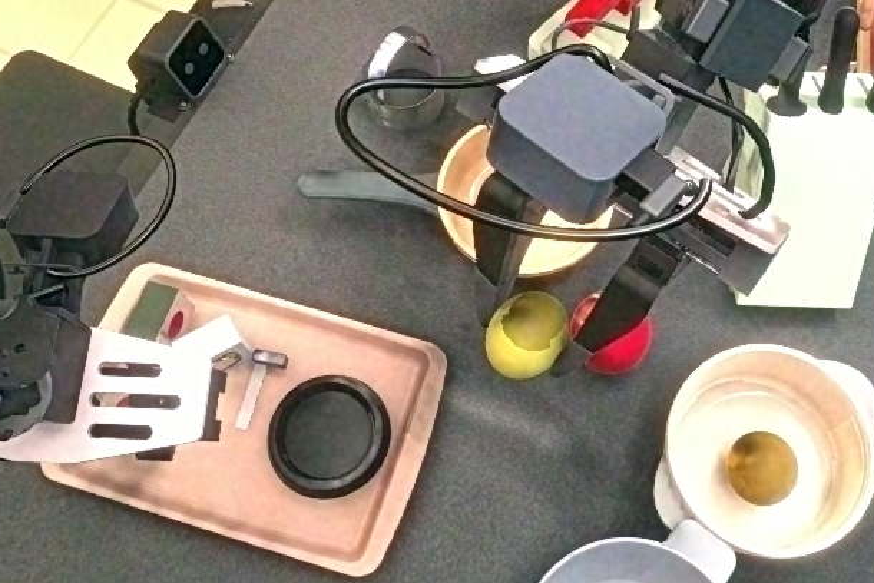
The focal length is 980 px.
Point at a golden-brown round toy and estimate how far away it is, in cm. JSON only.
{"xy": [760, 453], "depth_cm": 55.5}
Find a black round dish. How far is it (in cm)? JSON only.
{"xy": [337, 456], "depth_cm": 58.5}
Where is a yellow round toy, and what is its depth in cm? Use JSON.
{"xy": [535, 338], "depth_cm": 43.5}
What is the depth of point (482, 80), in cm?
35.2
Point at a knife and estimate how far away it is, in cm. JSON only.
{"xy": [834, 99], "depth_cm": 54.3}
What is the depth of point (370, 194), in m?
0.63
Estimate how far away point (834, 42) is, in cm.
53.2
